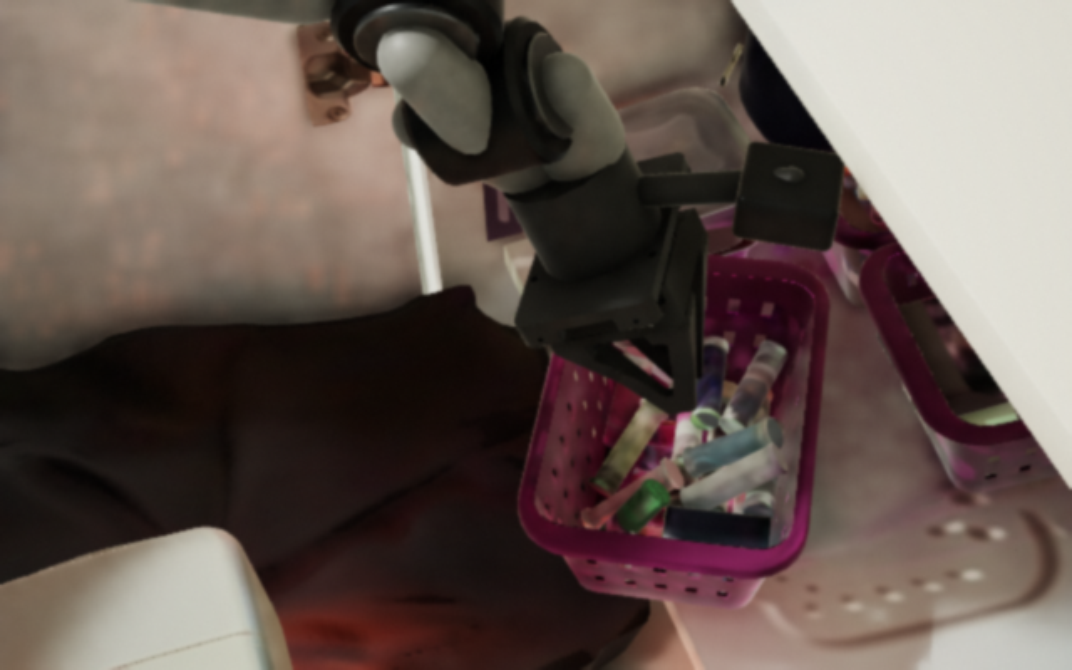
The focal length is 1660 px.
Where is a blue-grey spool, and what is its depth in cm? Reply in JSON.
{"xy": [756, 434], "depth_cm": 82.2}
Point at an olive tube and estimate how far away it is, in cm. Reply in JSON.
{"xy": [610, 481], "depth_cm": 85.9}
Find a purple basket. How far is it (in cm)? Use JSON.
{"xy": [885, 280], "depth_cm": 87.3}
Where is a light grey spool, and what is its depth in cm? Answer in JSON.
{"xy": [731, 474], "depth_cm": 81.4}
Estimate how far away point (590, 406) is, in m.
0.876
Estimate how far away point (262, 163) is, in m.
0.891
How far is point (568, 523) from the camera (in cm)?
83.2
